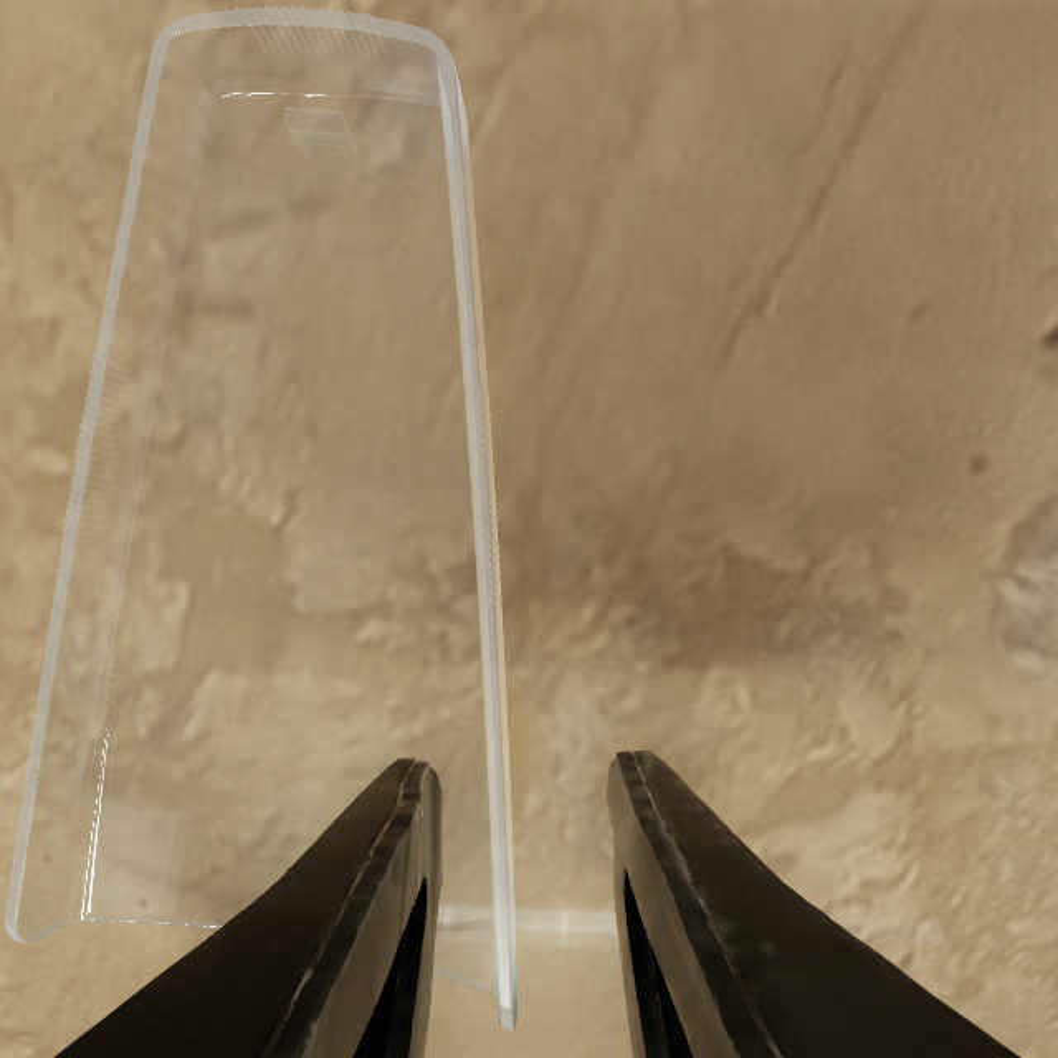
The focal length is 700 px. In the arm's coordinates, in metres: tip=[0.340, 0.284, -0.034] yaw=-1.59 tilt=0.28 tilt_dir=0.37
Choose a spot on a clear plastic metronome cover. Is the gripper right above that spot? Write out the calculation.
Clear plastic metronome cover: at (347, 293)
Going straight down, the gripper lands at: (538, 722)
Offset right in the picture ≈ -0.026 m
Offset up in the picture ≈ 0.068 m
Picture right, in the arm's axes = (cos(yaw), sin(yaw)) = (cos(-1.59), sin(-1.59)) = (-0.019, -1.000)
Picture up, in the arm's axes = (-sin(yaw), cos(yaw)) = (1.000, -0.019)
Move = offset right × picture right + offset up × picture up = -0.026 × (-0.019, -1.000) + 0.068 × (1.000, -0.019) = (0.068, 0.025) m
Target = tip + move = (0.340, 0.284) + (0.068, 0.025) = (0.408, 0.309) m
Distance to move = √(0.068² + 0.025²) = 0.072 m
Lined up (within 0.02 m)? 0.072 ≥ 0.02, so no
